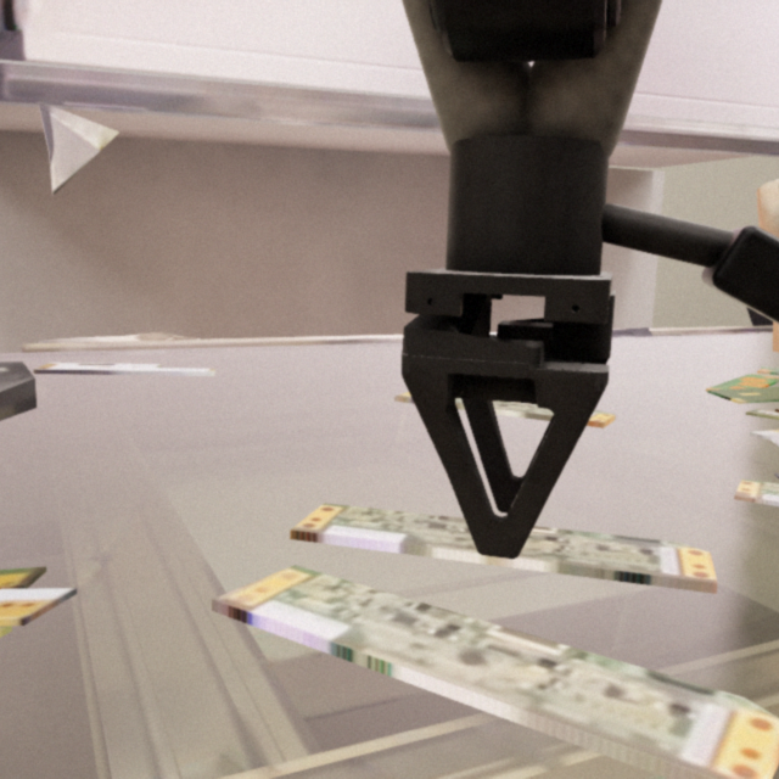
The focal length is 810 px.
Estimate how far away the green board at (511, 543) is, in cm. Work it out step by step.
Actual size ≈ 15.8 cm
Endpoints: (305, 517), (714, 570)
Apparent size = sqrt((714 - 305)^2 + (570 - 517)^2) = 412 px
Distance from the camera = focal length * actual size / apparent size = 810 * 15.8 / 412 = 31.1 cm
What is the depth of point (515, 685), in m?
0.209
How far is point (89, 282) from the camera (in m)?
1.227
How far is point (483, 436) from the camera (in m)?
0.339
